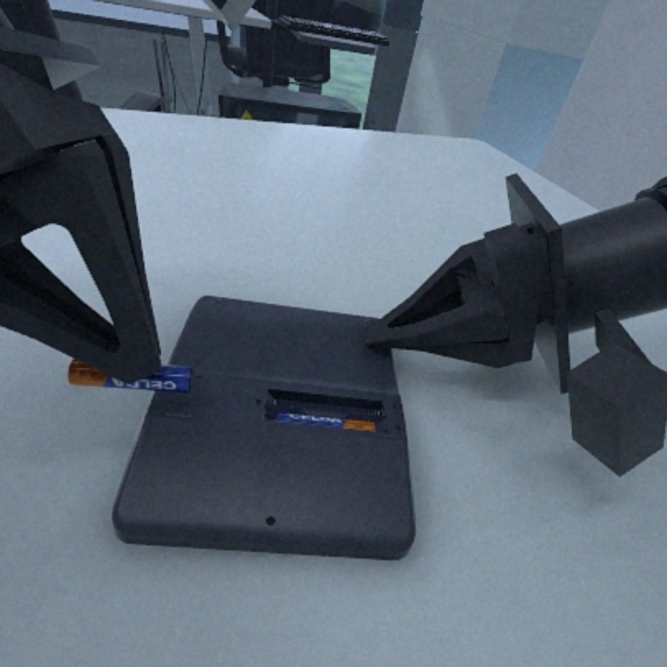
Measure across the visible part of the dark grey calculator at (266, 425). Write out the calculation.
True size ≈ 10.8 cm
Opposite edges: (143, 418), (407, 435)
Size in pixels = √((407 − 143)² + (435 − 418)²) = 265 px
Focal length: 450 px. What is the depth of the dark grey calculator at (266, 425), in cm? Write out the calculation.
Depth = focal length × true size ÷ size in pixels = 450 × 10.8 ÷ 265 = 18.3 cm
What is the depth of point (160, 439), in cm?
17.7
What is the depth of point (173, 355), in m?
0.22
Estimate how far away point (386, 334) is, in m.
0.25
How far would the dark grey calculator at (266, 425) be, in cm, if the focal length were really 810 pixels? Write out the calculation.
Depth = focal length × true size ÷ size in pixels = 810 × 10.8 ÷ 265 = 33.0 cm
